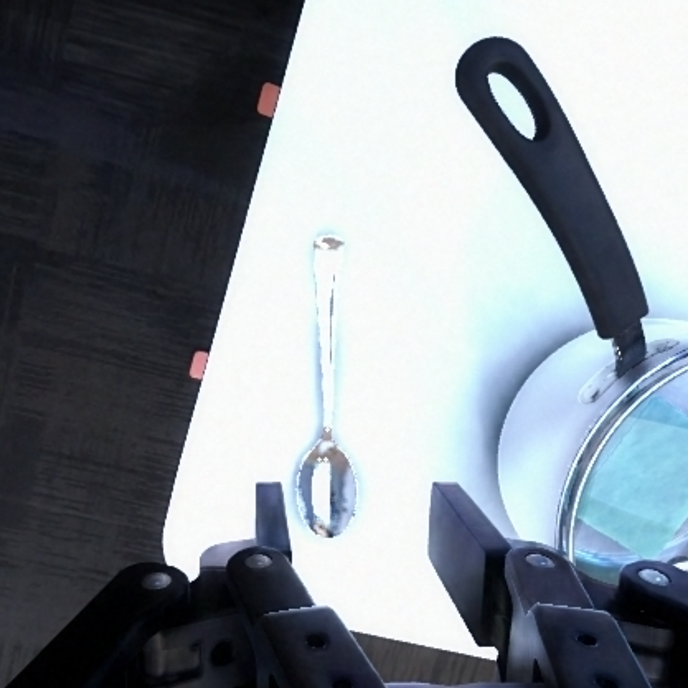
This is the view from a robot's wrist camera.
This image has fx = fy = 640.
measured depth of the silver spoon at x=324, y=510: 375 millimeters
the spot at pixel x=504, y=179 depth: 366 millimeters
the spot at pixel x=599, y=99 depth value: 367 millimeters
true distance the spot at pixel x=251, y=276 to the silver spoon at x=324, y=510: 143 millimeters
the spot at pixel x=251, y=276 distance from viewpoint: 352 millimeters
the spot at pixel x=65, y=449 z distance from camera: 959 millimeters
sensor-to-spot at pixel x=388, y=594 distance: 402 millimeters
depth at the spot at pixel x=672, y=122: 376 millimeters
